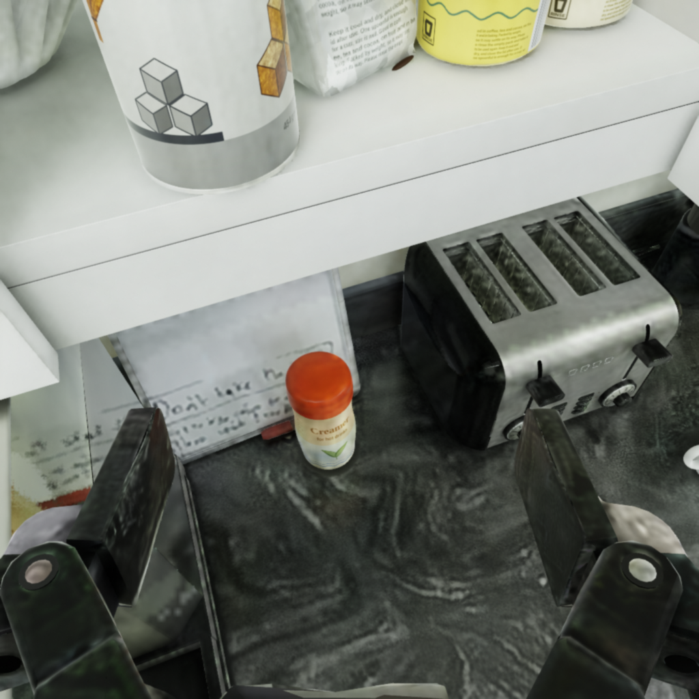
(1) camera to the creamer bottle at pixel <339, 437> distance pls
Give it in cm.
Solution: Somewhere near 67.1 cm.
(2) Given the spot at pixel <74, 144> and the spot at pixel <480, 505>, return the one farther from the camera.
Solution: Farther: the spot at pixel <480, 505>
(3) the spot at pixel <583, 557> or the spot at pixel <460, 488> nearer to camera
Solution: It's the spot at pixel <583, 557>.
(4) Can you tell how far the spot at pixel <650, 132> is from the camera, in cm?
Solution: The depth is 32.6 cm.
(5) Range to the spot at pixel <229, 133>, in cm?
Solution: Estimated at 23.1 cm.
(6) Tell me how far into the scene the spot at pixel <525, 180> sits, measured from the camera. Give it in cm.
Solution: 31.9 cm, roughly.
